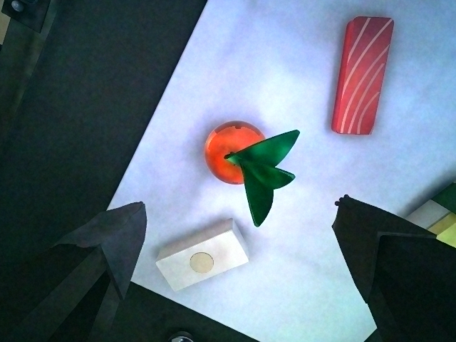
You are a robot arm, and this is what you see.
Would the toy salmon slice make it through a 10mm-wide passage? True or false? False
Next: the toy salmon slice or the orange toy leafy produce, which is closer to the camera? The orange toy leafy produce
